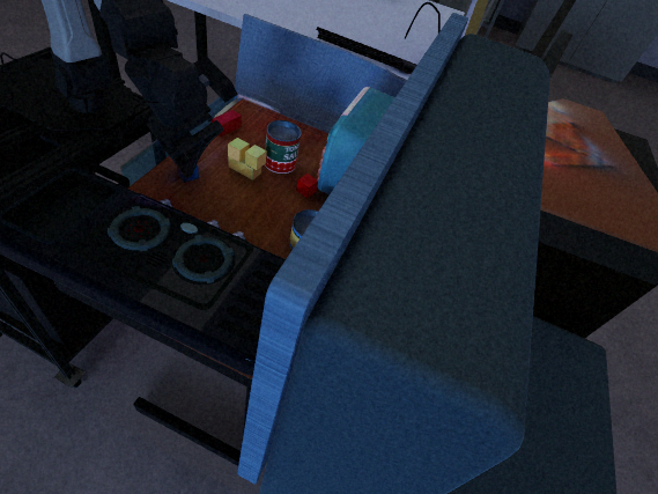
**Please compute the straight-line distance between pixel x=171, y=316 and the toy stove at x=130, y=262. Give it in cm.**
11.3 cm

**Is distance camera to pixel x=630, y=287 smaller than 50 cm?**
No

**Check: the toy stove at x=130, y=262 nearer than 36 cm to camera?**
No

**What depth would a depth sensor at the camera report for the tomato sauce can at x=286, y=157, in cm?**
79.4 cm

